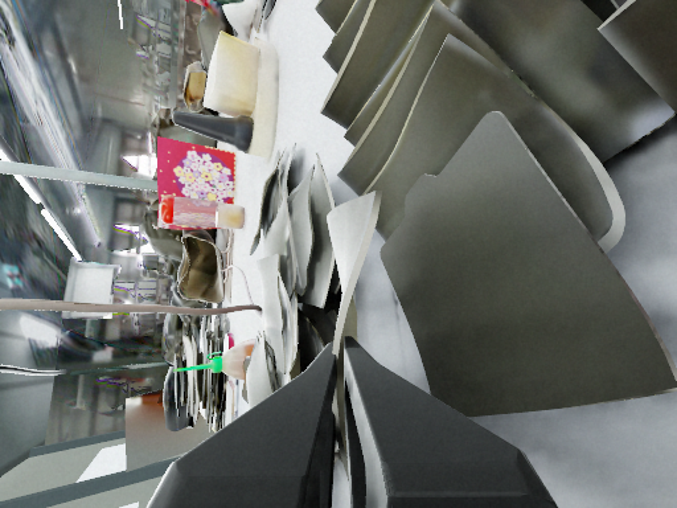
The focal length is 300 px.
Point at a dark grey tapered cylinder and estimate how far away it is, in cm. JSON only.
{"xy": [214, 127], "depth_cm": 54.5}
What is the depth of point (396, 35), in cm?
19.1
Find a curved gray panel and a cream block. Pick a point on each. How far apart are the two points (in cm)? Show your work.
Curved gray panel: at (505, 261), depth ≈ 14.1 cm
Cream block: at (250, 76), depth ≈ 54.9 cm
Difference across the image ≈ 40.5 cm
Depth difference = 54.9 − 14.1 = 40.8 cm
Straight-line distance = √(difference across the image² + depth difference²) = √(40.5² + 40.8²) = 57.5 cm
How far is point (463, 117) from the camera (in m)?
0.157
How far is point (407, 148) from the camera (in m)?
0.193
